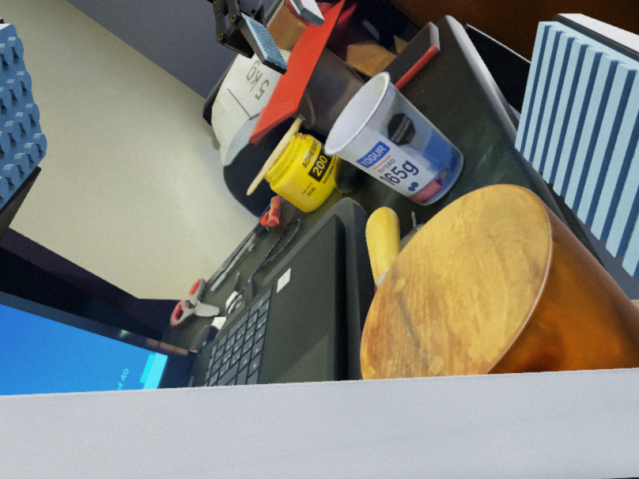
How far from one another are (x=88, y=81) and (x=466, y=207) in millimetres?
1737

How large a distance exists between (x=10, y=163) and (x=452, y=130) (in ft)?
1.485

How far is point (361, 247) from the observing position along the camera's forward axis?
0.493 m

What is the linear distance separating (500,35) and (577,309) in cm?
134.4

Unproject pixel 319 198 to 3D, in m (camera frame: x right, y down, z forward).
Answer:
(0.000, -0.049, 0.678)

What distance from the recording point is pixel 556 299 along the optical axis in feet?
0.535

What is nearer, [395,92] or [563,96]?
[563,96]

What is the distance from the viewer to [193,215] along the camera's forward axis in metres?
1.619

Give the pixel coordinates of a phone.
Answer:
(402, 72)

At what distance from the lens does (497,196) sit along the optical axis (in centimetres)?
20.4

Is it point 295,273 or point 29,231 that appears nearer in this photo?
point 295,273

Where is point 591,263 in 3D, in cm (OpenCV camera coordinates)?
(8.6, 0.8, 18.3)

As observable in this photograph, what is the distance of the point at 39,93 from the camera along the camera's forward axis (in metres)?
1.538

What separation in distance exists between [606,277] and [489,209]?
43 millimetres

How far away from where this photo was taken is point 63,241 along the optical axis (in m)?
1.263

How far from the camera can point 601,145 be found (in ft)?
0.252

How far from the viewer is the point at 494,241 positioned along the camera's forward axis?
191 mm

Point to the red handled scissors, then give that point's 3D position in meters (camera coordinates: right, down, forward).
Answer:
[198,294], at (-0.191, 0.087, 0.924)

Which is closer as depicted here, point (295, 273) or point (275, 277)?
point (295, 273)
